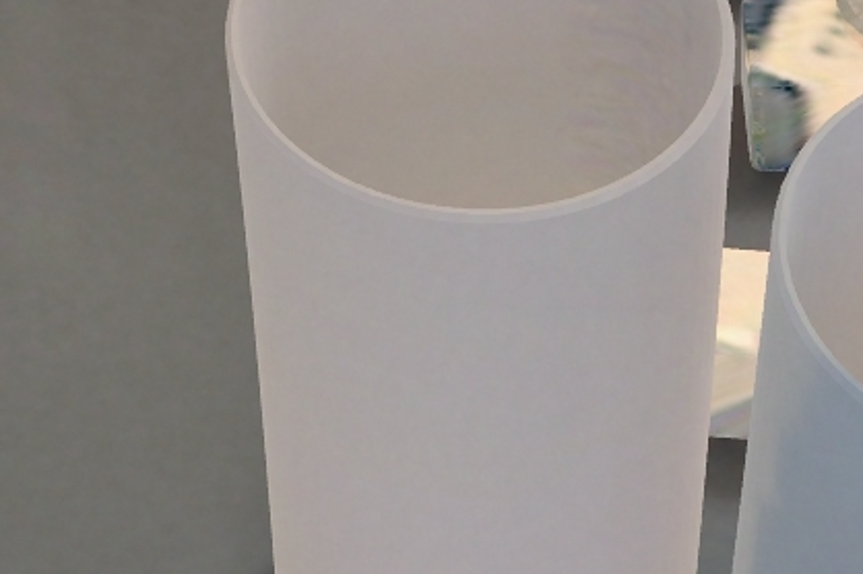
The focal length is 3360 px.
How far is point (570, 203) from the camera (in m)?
0.513
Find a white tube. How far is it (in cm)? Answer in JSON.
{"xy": [391, 170], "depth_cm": 61.5}
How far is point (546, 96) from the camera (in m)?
0.602
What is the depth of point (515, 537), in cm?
57.4
